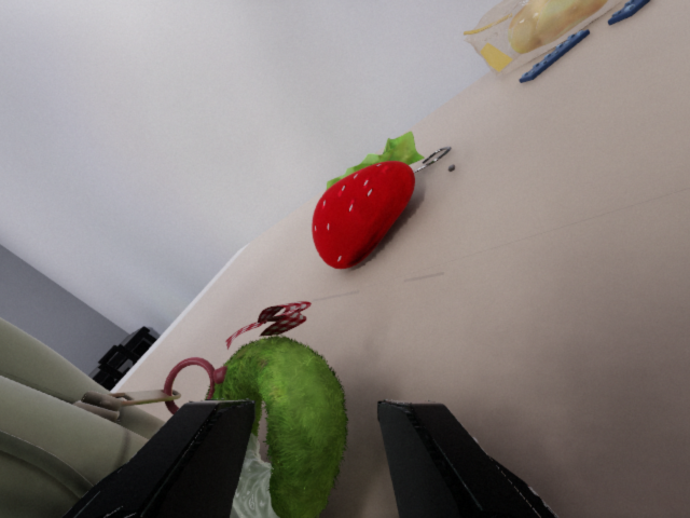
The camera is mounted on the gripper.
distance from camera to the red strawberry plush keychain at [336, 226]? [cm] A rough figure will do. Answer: 21 centimeters
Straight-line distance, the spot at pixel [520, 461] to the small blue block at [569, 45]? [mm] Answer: 339 millimeters
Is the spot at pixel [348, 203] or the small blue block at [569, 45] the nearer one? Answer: the spot at pixel [348, 203]
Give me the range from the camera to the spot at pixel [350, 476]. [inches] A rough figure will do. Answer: 4 inches
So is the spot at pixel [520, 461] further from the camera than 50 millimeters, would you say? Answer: yes
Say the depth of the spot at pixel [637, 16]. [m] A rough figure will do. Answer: 0.22 meters
